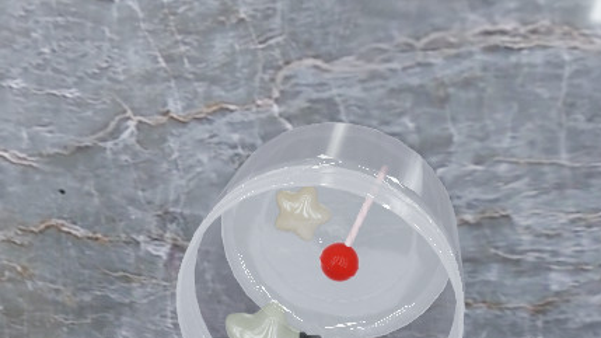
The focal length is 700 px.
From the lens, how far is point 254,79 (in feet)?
0.784

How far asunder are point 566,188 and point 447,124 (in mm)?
44

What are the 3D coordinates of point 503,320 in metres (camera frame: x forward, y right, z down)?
(0.253, 0.071, 0.053)

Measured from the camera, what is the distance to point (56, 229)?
27.0 cm

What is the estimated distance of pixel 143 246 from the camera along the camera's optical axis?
0.267 m

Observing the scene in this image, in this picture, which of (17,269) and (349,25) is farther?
(17,269)

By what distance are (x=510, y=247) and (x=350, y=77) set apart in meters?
0.080

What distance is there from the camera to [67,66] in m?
0.248

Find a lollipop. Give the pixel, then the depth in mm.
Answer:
(334, 260), 237 mm

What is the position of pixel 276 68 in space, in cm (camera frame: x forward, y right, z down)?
(23.7, -0.8, -3.4)

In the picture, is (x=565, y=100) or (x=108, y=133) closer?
(x=565, y=100)

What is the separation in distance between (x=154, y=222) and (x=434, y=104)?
11.1 cm

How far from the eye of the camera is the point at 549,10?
8.58 inches

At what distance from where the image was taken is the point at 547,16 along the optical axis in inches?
8.61

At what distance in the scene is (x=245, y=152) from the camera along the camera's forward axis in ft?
0.813

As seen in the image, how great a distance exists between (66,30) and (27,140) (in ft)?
0.153

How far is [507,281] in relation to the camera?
24.8cm

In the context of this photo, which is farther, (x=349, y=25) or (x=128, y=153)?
(x=128, y=153)
